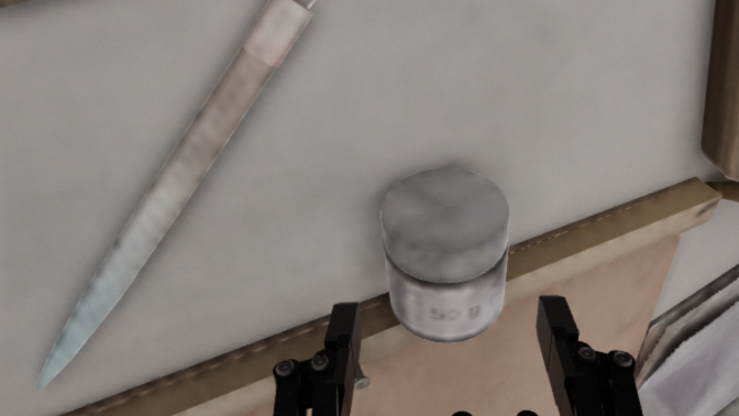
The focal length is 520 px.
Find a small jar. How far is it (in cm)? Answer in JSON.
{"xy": [467, 303], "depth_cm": 19.9}
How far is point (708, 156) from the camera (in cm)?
28.7
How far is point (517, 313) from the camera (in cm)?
31.2
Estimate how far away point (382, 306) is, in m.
0.25
